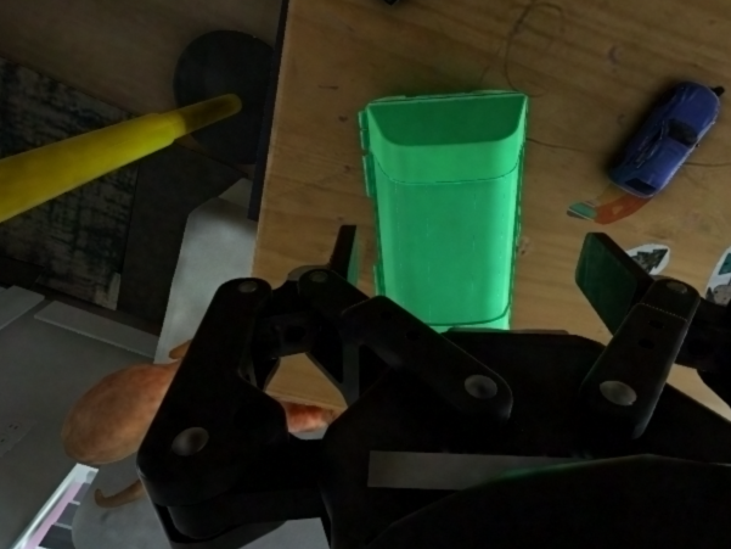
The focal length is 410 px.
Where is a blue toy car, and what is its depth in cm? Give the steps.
Location: (650, 163)
Opposite edges: (644, 123), (688, 155)
Size in the image = √((688 − 644)² + (155 − 123)²) = 54 px
Real size ≈ 3.1 cm
Depth = focal length × real size / size in the image = 410 × 3.1 / 54 = 23.5 cm
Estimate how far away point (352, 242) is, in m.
0.139
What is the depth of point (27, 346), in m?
1.321
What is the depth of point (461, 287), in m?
0.208
